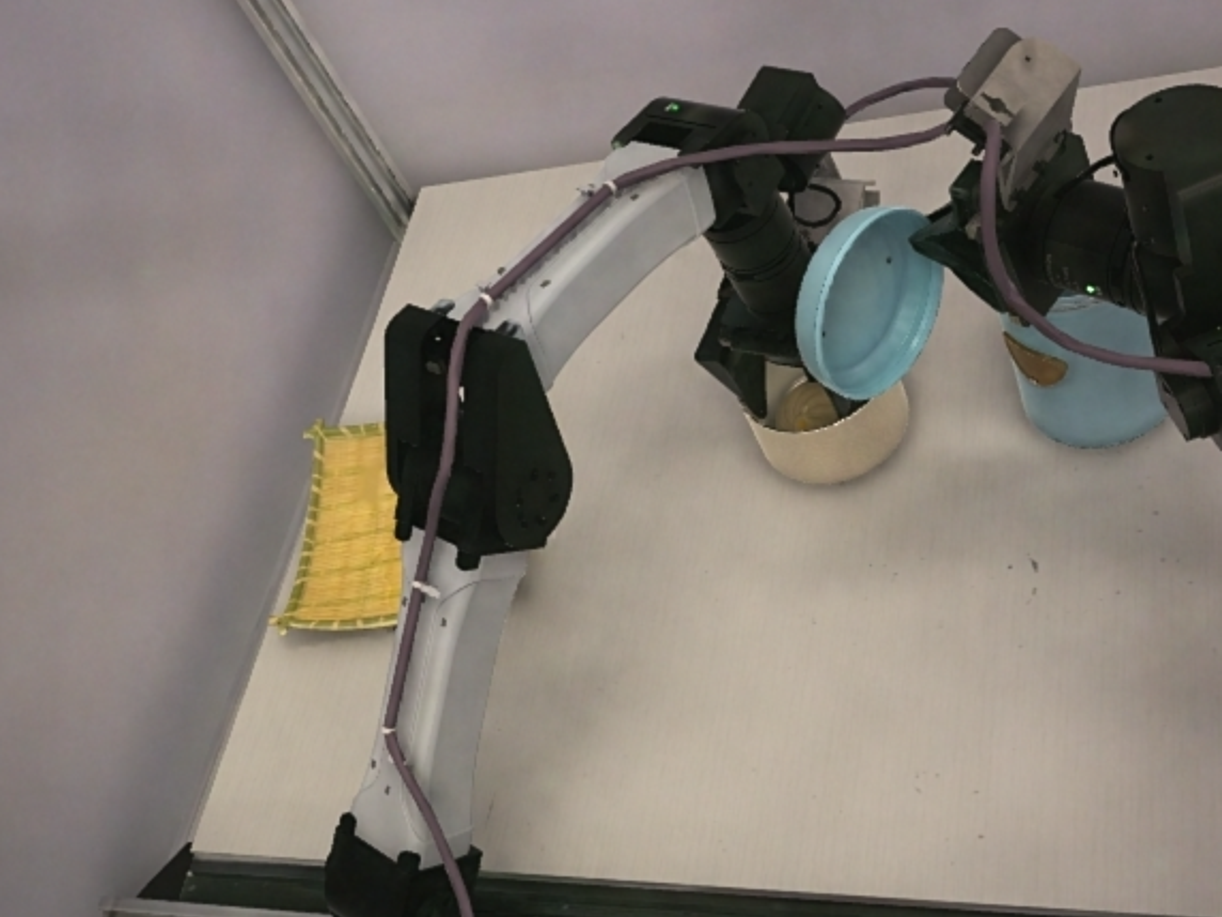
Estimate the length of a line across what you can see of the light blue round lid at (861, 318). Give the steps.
Physical size ≈ 11.1 cm
Opposite edges: (833, 390), (906, 207)
Size in the image = √((906 − 833)² + (390 − 207)²) = 197 px
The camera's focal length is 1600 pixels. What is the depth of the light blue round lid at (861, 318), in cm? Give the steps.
Distance from the camera = focal length × physical size ÷ size in the image = 1600 × 11.1 ÷ 197 = 90.2 cm
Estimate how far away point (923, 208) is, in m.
1.316
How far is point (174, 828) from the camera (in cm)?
130.1
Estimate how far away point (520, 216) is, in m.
1.519
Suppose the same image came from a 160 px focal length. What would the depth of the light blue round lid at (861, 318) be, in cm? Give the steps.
Distance from the camera = focal length × physical size ÷ size in the image = 160 × 11.1 ÷ 197 = 9.0 cm
